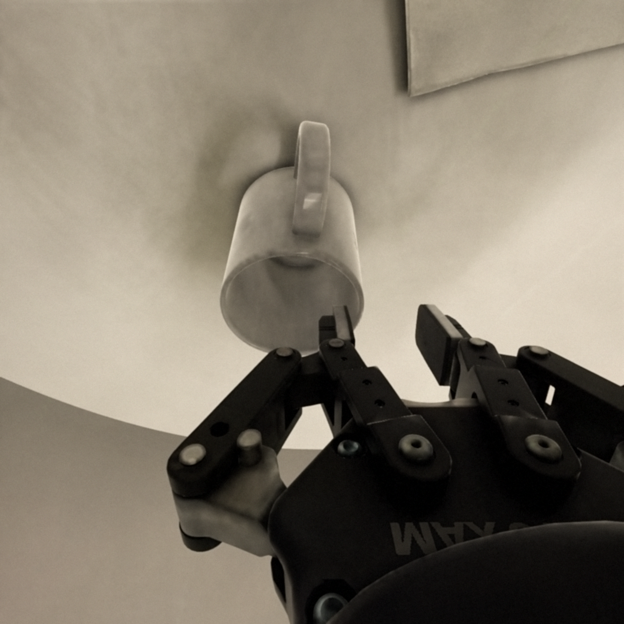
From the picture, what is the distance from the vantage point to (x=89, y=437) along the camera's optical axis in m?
0.67

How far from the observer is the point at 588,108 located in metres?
0.21

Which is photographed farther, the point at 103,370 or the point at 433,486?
the point at 103,370

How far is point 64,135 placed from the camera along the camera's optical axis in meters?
0.22

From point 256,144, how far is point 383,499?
0.706ft

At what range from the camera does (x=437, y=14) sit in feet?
0.57

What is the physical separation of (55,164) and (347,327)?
8.83 inches

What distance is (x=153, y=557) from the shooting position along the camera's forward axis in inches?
23.17

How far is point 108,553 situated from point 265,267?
597 mm

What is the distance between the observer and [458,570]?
0.125 feet

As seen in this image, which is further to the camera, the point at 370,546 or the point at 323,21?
the point at 323,21

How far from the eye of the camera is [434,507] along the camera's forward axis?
0.07m

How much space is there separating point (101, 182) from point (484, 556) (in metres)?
0.28

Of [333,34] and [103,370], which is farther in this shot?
[103,370]

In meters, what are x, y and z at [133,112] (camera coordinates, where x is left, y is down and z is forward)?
(0.105, -0.118, 0.208)

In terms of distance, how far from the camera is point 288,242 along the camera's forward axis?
0.564 feet

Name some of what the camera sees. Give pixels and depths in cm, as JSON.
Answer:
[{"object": "white mug", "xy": [263, 290], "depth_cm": 25.0}]

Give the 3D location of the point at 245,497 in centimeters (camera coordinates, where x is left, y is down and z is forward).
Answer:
(1.4, 4.0, 7.7)
